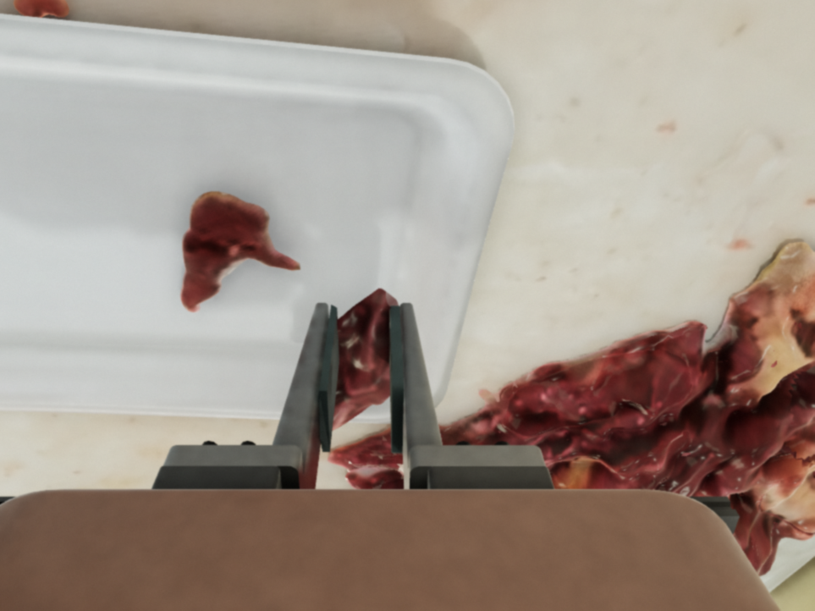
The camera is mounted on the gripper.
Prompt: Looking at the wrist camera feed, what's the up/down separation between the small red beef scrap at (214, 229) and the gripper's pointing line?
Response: up by 1.2 in

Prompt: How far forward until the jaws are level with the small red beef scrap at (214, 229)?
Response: around 0.5 in

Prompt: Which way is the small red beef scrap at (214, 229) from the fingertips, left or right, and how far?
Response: left by 1.8 in

